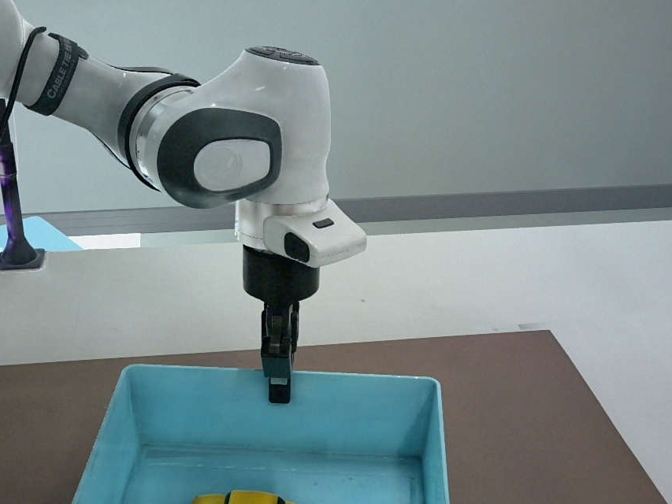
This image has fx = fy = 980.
Is pixel (581, 313) more distant from the camera than 70 cm? Answer yes or no. -> yes
Farther one, pixel (95, 493) or pixel (102, 281)? Reply in plain English. -> Of the two, pixel (95, 493) and pixel (102, 281), the farther is pixel (102, 281).
What's the distance to pixel (500, 421) from the camera position in centimeters? Reply in plain English. -> Looking through the camera, pixel (500, 421) is about 119 cm away.
